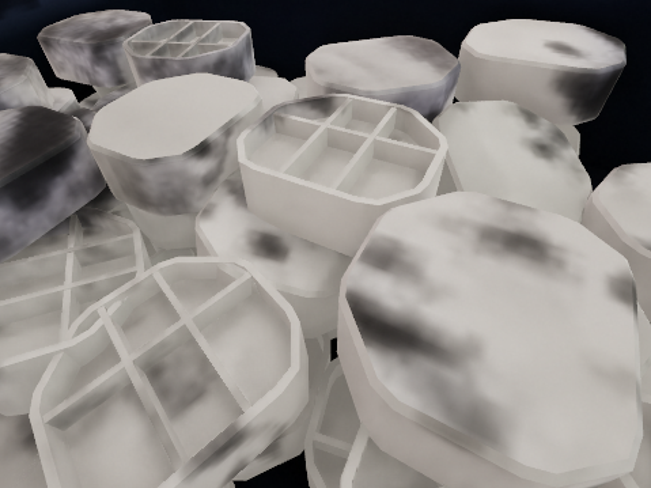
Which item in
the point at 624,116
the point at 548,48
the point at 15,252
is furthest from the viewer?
the point at 624,116

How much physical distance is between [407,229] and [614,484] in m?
0.04

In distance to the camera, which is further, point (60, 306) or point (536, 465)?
point (60, 306)

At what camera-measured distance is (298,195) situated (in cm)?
7.8

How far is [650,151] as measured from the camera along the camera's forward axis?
150mm

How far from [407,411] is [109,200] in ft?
0.35

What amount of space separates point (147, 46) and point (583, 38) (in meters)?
0.15

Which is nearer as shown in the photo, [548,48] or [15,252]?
[15,252]

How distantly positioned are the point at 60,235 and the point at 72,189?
0.047 ft

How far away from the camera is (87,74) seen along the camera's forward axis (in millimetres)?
143

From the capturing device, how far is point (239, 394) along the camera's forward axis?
0.206 ft

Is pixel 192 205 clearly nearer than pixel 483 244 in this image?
No

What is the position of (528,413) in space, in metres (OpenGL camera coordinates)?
(0.023, -0.019, -0.048)

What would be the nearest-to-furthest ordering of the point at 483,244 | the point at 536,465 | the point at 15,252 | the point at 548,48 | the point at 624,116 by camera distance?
the point at 536,465 < the point at 483,244 < the point at 15,252 < the point at 548,48 < the point at 624,116

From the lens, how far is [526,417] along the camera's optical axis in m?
0.05

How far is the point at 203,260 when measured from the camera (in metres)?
0.08

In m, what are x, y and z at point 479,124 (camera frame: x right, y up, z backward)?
(0.044, 0.035, -0.112)

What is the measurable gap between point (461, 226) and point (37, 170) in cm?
9.2

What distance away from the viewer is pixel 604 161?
15.9 cm

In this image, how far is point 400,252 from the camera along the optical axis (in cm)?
6.4

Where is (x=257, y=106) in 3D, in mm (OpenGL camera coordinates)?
(-19, 38, -101)

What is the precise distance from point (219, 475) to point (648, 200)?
113mm

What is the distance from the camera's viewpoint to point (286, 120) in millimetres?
95
